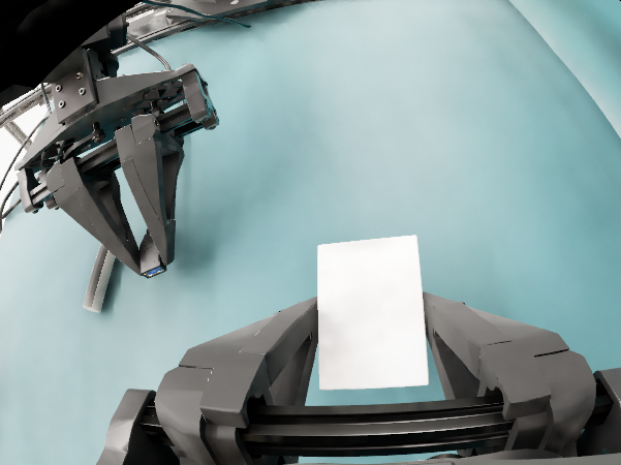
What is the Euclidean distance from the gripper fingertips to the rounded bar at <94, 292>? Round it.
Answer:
22 cm
